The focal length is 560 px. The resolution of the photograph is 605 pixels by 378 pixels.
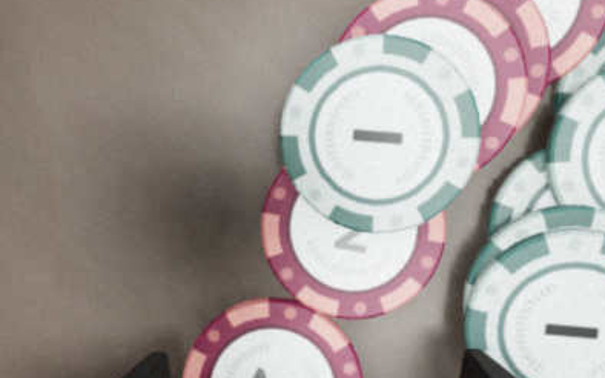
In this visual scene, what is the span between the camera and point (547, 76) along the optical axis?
114 mm

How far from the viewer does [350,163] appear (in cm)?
11.4

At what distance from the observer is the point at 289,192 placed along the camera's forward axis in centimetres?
12.1

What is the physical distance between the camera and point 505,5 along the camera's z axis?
11.3 centimetres

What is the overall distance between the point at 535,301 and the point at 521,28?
5.4 cm

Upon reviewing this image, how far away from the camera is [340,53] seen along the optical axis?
0.111m

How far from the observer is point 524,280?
0.108m

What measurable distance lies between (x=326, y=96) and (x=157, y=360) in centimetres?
6.0

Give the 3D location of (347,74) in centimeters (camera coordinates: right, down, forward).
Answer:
(0.9, -2.2, 11.2)

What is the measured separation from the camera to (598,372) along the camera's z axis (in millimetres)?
110

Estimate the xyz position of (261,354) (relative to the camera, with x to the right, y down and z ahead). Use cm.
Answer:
(-0.9, 3.6, 12.1)

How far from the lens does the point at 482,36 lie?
0.111 metres

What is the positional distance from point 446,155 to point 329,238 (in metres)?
0.030

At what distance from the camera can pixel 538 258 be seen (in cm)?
10.7

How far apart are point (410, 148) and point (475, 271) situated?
2.8 centimetres

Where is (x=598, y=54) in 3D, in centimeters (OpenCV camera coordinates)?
(6.2, -2.8, 11.9)
